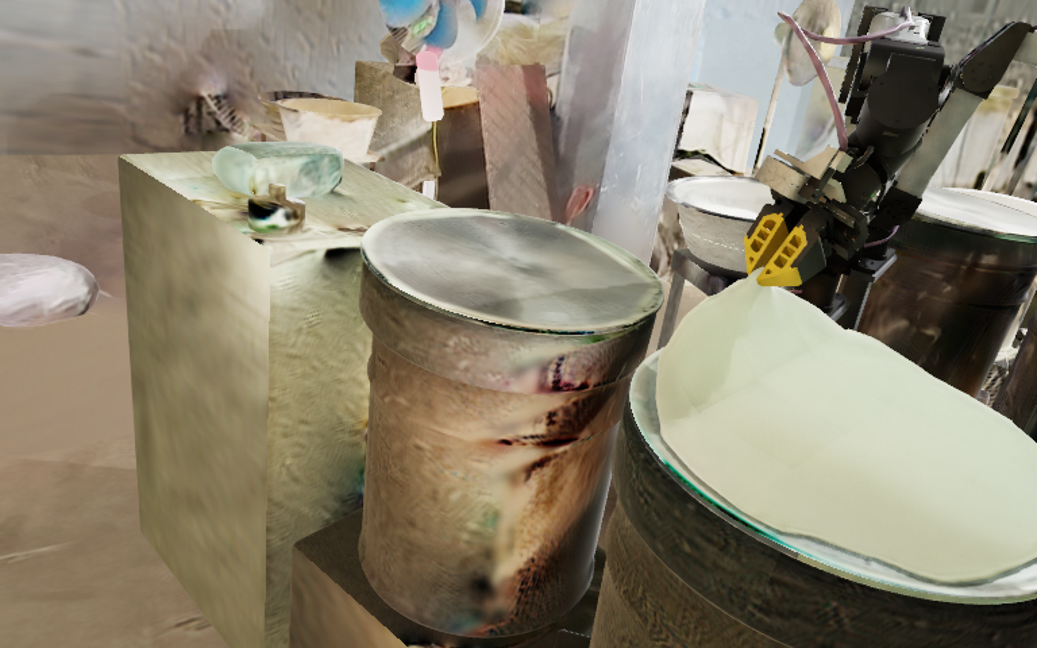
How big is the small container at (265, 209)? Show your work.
Actual size ≈ 7.8 cm
Opposite edges: (248, 209), (304, 209)
Size in the image = 304 - 248 = 56 px
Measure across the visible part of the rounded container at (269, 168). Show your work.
Actual size ≈ 20.7 cm
Opposite edges: (213, 168), (342, 168)
Size in the image = 342 - 213 = 129 px
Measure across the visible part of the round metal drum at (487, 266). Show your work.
Actual size ≈ 37.9 cm
Opposite edges: (360, 241), (664, 302)
Size in the image = √((664 - 360)² + (302 - 241)²) = 310 px
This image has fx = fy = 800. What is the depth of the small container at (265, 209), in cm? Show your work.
Distance from the camera = focal length · actual size / size in the image = 800 · 7.8 / 56 = 111.4 cm
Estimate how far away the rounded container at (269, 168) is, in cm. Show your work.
Distance from the camera = focal length · actual size / size in the image = 800 · 20.7 / 129 = 128.4 cm
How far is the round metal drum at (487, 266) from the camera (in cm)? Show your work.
Distance from the camera = focal length · actual size / size in the image = 800 · 37.9 / 310 = 97.8 cm
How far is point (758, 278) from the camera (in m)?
0.768
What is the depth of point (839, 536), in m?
0.570
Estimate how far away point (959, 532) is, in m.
0.597
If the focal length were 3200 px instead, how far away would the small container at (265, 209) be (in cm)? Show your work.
Distance from the camera = focal length · actual size / size in the image = 3200 · 7.8 / 56 = 445.7 cm
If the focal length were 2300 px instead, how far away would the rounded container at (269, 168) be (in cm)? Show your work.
Distance from the camera = focal length · actual size / size in the image = 2300 · 20.7 / 129 = 369.1 cm
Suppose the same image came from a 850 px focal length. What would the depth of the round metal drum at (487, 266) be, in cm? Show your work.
Distance from the camera = focal length · actual size / size in the image = 850 · 37.9 / 310 = 103.9 cm
